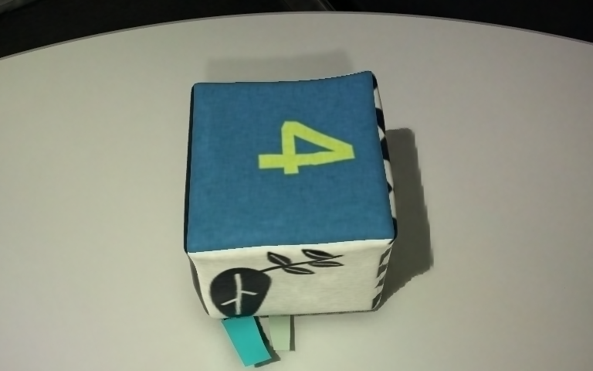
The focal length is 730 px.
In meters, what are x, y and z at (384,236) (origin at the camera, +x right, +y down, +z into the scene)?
(0.033, 0.019, 0.272)

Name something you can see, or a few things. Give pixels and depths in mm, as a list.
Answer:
- blue patterned cube (286, 205): 275 mm

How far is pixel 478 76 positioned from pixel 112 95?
0.668ft

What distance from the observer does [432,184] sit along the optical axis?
1.230 ft

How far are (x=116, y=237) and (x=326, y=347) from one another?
11.6 cm

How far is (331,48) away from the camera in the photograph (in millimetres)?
420

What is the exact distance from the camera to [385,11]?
3.847 feet

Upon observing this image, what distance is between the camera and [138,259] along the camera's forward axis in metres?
0.355

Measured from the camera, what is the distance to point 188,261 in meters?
0.354

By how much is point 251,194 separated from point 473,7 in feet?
2.489

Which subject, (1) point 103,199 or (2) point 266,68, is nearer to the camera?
(1) point 103,199

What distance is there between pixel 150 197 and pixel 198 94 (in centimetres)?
8.9

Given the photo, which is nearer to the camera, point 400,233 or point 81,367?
point 81,367

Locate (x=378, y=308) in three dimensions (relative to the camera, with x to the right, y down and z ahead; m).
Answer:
(0.038, 0.057, 0.342)

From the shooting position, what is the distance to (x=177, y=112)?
39.8 centimetres

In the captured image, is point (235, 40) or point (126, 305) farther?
point (235, 40)

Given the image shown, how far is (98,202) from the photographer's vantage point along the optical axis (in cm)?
37.1

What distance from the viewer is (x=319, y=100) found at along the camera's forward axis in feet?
0.982
